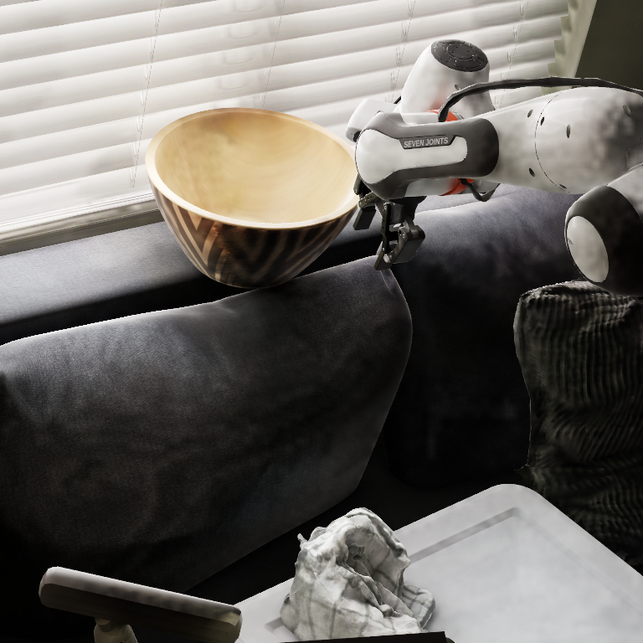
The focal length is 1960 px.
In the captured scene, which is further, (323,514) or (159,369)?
(323,514)

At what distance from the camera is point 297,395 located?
8.677 ft

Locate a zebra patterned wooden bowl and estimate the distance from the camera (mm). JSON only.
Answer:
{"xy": [271, 171], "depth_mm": 2833}

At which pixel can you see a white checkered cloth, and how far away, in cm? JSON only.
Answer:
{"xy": [366, 566], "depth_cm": 251.7}

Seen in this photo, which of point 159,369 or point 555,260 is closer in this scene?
point 159,369

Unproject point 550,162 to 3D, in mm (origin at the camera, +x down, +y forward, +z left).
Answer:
(-163, 2001, -233)

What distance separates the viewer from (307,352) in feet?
8.77

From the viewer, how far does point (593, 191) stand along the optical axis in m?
1.90

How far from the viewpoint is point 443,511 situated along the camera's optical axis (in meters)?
2.74

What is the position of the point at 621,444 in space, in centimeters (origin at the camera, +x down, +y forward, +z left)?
(18.0, 288.8, -44.2)

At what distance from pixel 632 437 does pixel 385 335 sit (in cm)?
41.4

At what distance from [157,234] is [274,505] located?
427 mm

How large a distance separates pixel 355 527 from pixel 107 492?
33.2 centimetres

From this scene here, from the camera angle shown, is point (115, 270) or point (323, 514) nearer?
point (115, 270)

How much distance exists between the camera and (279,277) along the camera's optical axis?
2.70 meters

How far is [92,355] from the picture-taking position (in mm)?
2550

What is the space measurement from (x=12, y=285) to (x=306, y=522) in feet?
1.87

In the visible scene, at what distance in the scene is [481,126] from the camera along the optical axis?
2.06 m

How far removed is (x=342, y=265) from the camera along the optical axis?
2.79 m
